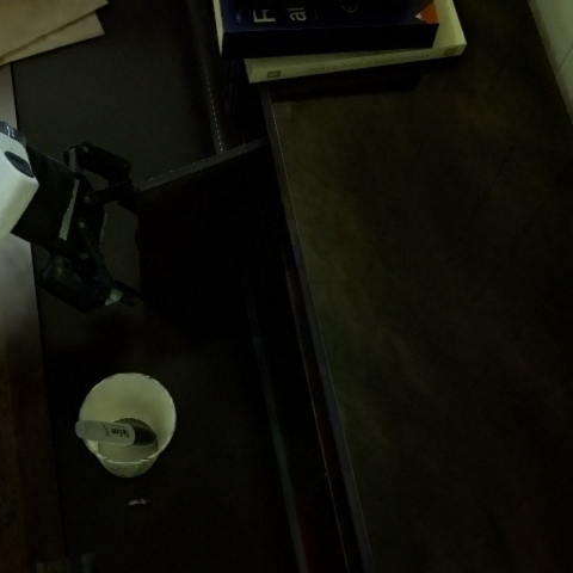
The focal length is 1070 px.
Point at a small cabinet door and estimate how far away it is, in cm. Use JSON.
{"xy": [185, 199], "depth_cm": 99.3}
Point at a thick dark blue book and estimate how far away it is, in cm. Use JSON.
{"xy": [353, 31], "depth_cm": 93.0}
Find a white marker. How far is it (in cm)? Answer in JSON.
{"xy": [90, 427], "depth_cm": 96.0}
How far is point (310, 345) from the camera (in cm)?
98.9
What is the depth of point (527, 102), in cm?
96.4
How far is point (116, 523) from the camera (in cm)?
105.0
